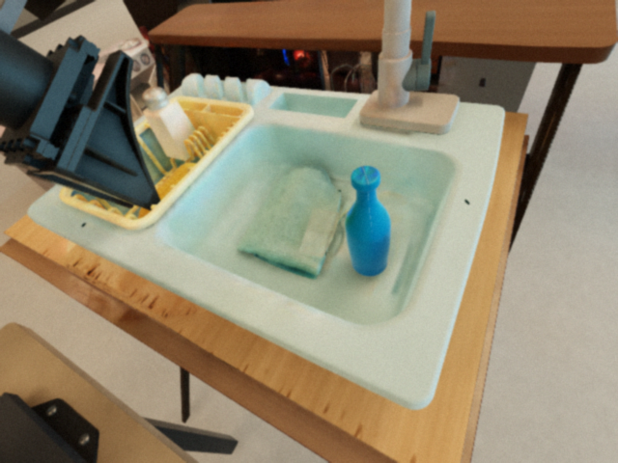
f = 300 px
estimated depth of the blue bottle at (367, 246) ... 8.5 inches
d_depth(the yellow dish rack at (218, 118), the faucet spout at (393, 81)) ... 3.0 inches
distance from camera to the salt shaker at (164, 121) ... 12.7 inches
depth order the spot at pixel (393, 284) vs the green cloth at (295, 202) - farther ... The green cloth at (295, 202)
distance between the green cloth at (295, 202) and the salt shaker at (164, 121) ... 6.6 inches
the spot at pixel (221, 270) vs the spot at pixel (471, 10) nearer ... The spot at pixel (221, 270)
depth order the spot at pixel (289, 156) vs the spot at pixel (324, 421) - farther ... The spot at pixel (289, 156)
